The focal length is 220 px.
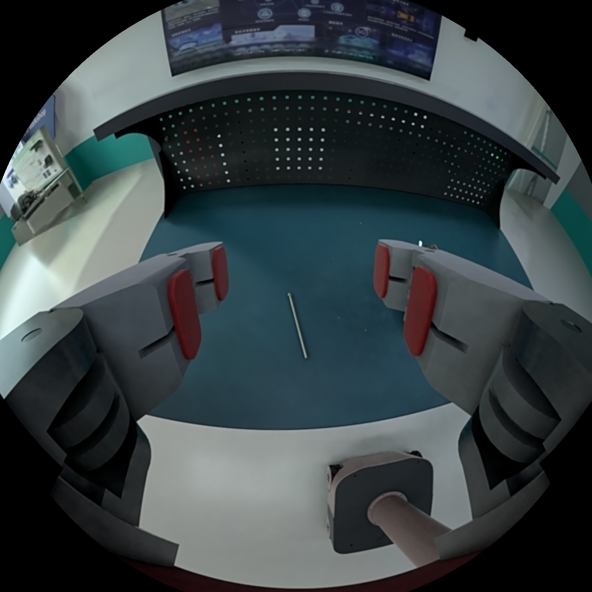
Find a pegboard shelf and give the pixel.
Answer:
(186, 96)

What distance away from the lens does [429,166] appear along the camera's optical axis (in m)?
0.62

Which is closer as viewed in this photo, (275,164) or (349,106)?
(349,106)

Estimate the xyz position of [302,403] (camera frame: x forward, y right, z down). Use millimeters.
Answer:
(384, 13, 206)

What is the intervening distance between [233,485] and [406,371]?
1.11m

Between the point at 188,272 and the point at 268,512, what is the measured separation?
1.34 m

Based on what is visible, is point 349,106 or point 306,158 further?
point 306,158

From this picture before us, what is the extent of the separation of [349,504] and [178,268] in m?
1.08

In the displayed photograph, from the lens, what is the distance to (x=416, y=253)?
0.09m

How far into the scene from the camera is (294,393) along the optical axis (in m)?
0.39

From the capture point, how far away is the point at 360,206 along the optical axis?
0.67 m

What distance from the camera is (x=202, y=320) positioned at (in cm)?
46.7

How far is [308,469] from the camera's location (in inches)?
34.88

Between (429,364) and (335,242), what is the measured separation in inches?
21.89

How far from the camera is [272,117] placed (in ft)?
1.66

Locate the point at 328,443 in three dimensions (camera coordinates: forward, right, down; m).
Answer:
(0.959, 0.169, 0.775)

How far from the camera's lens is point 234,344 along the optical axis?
17.38 inches
